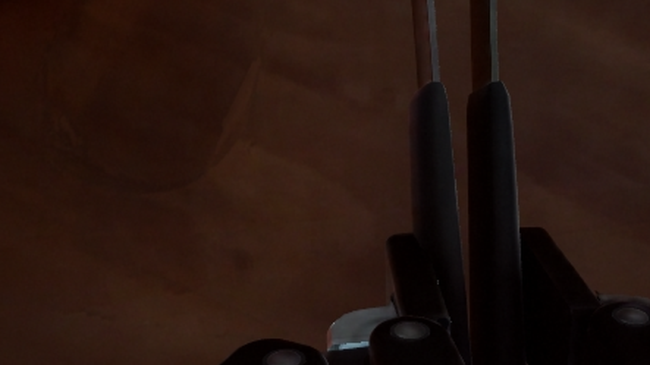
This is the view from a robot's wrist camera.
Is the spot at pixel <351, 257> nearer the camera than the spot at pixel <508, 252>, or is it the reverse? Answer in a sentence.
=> Of the spot at pixel <508, 252> and the spot at pixel <351, 257>, the one nearer the lens is the spot at pixel <508, 252>.
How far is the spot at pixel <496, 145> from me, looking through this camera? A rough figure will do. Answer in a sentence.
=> The spot at pixel <496, 145> lies at roughly 16 cm from the camera.
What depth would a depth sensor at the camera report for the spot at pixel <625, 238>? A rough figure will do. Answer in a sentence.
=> The spot at pixel <625, 238> appears at a camera distance of 29 cm.
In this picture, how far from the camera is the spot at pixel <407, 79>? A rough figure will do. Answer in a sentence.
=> The spot at pixel <407, 79> lies at roughly 28 cm from the camera.
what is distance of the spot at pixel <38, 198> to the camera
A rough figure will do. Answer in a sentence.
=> The estimated depth of the spot at pixel <38, 198> from the camera is 28 cm.
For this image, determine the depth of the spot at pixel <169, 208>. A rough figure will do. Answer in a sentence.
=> The distance between the lens and the spot at pixel <169, 208> is 28 cm.
